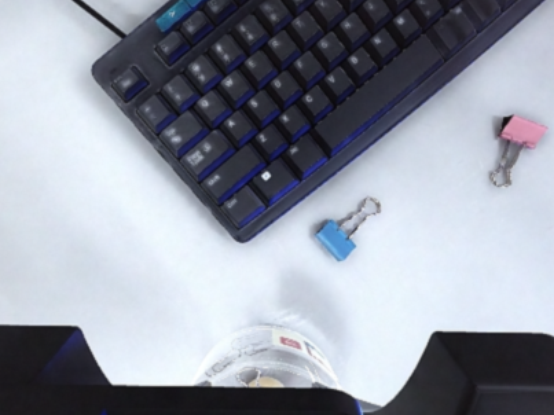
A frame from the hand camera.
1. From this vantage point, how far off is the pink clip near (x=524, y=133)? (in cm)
24.5 cm.
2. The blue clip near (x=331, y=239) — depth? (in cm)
23.1 cm.
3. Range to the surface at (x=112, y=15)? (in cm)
24.9 cm.
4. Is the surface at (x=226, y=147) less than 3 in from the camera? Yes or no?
No.
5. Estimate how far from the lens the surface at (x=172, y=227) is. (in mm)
238 mm.
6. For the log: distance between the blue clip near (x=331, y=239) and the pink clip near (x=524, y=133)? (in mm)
153 mm.
